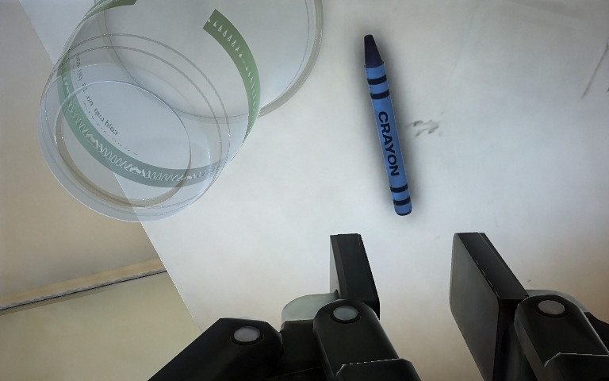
(1) camera distance: the clear container at (112,114) less than the blue writing utensil at (384,107)? Format: JSON
Solution: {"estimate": true}
(2) distance from camera to the spot at (155,247)? Give it in cm. Format: JSON
Solution: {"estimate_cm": 35.4}
(3) Depth reading at the spot at (589,305)? Give it in cm. Format: JSON
Solution: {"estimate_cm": 34.1}
(4) Please report the distance between the lens and the spot at (38,82). Give it in cm. Format: JSON
Solution: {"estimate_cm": 55.0}
(5) Which lies at a shorter distance from the camera: the spot at (384,48) or the spot at (214,297)? Format: JSON
Solution: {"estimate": "spot at (384,48)"}
(6) Which of the spot at (196,226) and the spot at (508,13) is at the front, depth-wise? Format: JSON
Solution: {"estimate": "spot at (508,13)"}
